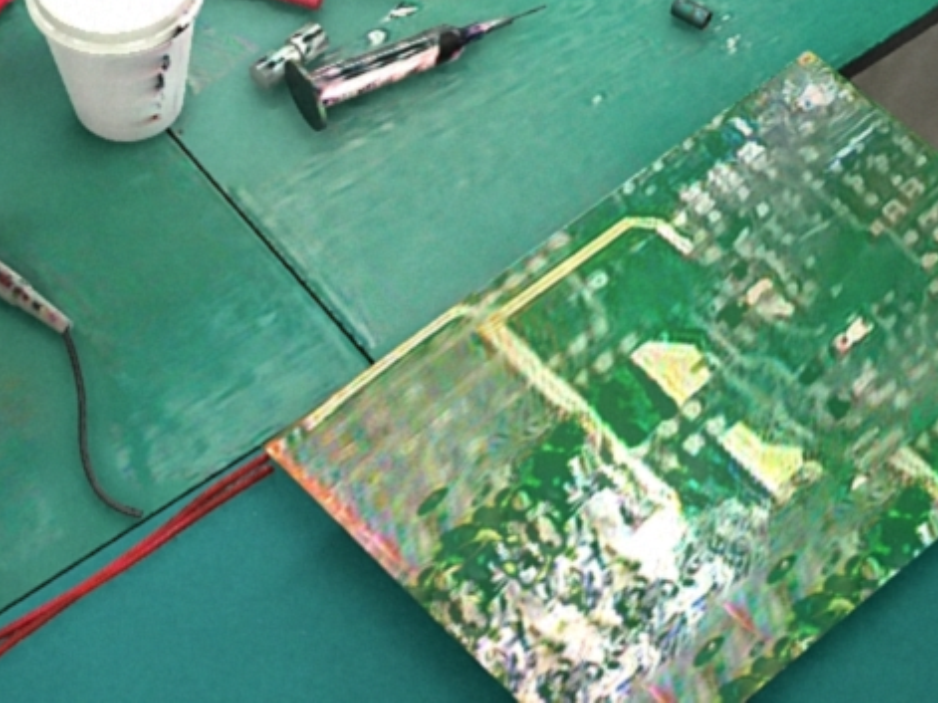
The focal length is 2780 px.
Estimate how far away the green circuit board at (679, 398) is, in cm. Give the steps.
Actual span ≈ 21.6 cm
Opposite edges: (558, 231), (840, 620)
Span in the image = √((840 − 558)² + (620 − 231)²) = 480 px
Depth = focal length × actual span ÷ span in the image = 2780 × 21.6 ÷ 480 = 125.1 cm
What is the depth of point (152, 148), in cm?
132.2
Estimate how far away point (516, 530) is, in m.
1.152
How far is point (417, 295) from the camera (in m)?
1.268
